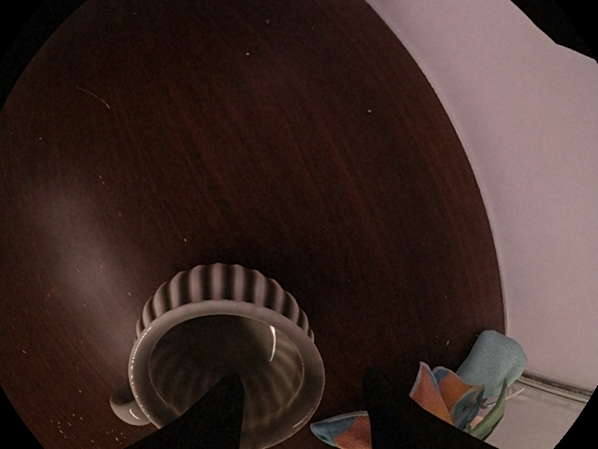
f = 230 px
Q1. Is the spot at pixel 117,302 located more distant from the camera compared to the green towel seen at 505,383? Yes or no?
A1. no

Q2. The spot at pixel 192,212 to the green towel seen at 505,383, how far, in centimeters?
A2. Somewhere around 37.9cm.

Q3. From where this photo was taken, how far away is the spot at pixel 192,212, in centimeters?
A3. About 14.6cm.

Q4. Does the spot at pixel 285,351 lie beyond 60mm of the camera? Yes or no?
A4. yes

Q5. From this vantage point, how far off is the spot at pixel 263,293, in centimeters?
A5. It's 10.1cm away.

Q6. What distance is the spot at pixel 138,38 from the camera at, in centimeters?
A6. Estimated at 12.9cm.

